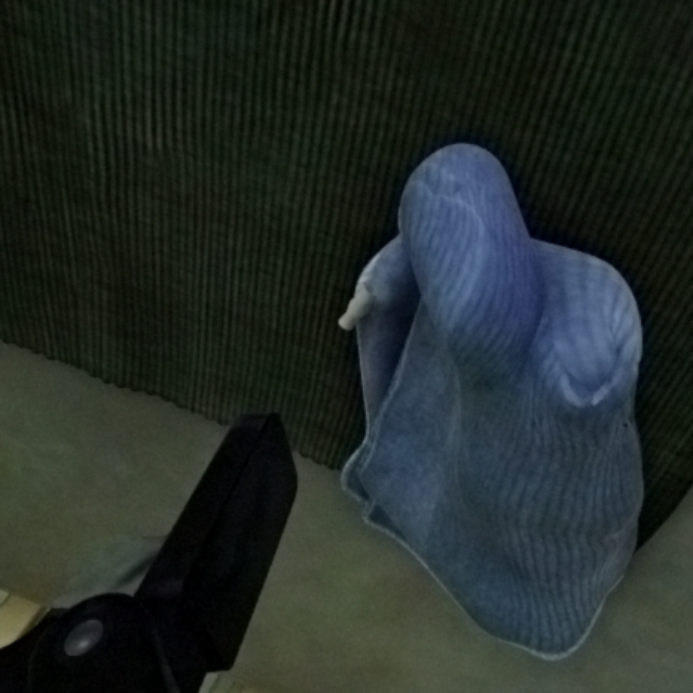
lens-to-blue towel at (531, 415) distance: 121 mm.
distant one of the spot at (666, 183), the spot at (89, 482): The spot at (89, 482).
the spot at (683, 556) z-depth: 188 mm.
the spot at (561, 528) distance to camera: 147 mm.
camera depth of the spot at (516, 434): 127 mm.
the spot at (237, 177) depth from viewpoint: 175 mm.
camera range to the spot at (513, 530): 157 mm.
